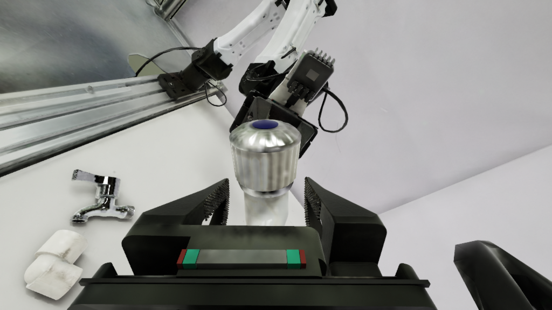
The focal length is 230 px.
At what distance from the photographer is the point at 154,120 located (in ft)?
1.687

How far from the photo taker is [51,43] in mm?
393

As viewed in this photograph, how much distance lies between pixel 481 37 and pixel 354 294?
882 mm

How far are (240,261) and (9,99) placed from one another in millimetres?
433

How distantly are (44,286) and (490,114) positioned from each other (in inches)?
41.73

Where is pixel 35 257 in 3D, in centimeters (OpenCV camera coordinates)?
(-26.8, 11.5, 25.3)

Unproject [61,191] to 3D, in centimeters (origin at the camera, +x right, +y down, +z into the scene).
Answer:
(-29.3, 5.1, 31.0)

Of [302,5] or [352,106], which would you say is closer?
[302,5]

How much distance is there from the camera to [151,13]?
718 millimetres

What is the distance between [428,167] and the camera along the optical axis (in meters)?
0.807

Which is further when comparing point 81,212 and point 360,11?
point 360,11

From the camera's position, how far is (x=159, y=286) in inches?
2.54

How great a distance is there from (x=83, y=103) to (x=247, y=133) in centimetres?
41.9

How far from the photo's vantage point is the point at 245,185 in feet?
0.405

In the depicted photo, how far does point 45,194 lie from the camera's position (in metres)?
0.294

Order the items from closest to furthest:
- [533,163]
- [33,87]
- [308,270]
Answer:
[308,270]
[33,87]
[533,163]

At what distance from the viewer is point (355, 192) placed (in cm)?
89.7
